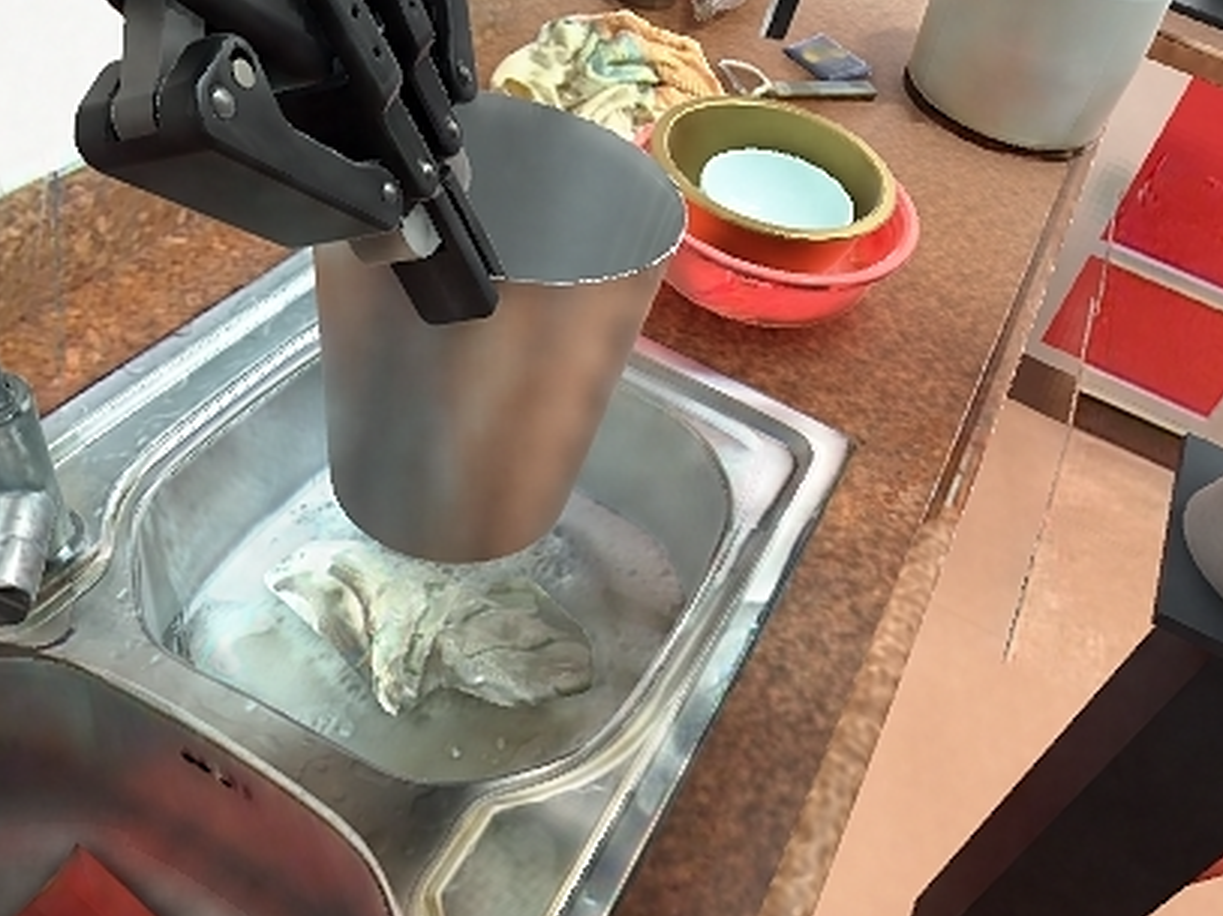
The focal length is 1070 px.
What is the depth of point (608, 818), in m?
0.526
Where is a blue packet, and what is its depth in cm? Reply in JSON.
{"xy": [842, 67], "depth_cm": 117.8}
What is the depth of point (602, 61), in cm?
99.3
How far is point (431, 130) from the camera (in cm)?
25.0
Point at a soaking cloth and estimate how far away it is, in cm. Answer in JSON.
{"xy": [368, 590], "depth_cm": 72.5}
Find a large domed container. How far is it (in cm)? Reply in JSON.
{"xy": [1020, 49], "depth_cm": 105.4}
